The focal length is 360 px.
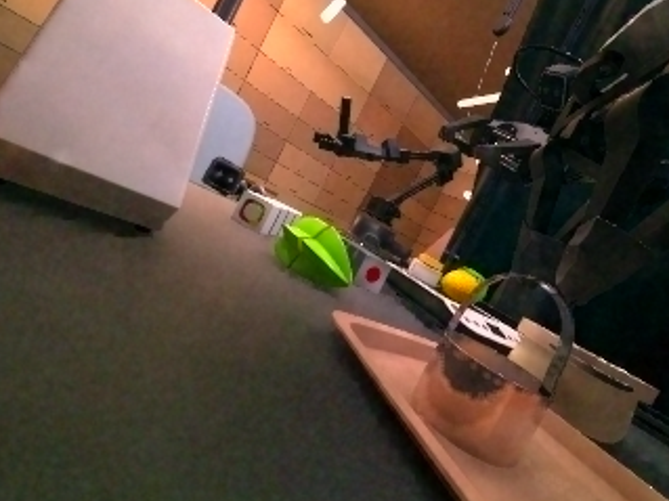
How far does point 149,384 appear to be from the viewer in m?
0.100

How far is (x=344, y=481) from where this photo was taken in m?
0.091

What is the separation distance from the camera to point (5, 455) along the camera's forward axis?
0.069m

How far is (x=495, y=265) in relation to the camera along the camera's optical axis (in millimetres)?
818

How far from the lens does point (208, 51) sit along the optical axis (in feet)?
0.785

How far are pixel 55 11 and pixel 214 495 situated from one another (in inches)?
8.75

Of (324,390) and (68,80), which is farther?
(68,80)

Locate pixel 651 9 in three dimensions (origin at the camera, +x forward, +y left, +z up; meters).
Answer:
(0.119, -0.122, 0.092)

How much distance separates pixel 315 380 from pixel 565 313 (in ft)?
0.368

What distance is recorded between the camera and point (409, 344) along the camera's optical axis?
21.4cm

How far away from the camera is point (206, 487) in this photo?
0.248 ft

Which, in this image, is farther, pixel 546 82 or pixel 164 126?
pixel 546 82

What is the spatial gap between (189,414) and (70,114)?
158 millimetres

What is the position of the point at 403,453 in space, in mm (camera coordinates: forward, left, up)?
(114, -25, -69)

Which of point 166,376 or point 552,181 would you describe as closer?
point 166,376

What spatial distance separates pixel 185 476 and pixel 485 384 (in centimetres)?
10.0

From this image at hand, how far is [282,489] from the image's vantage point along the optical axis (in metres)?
0.082
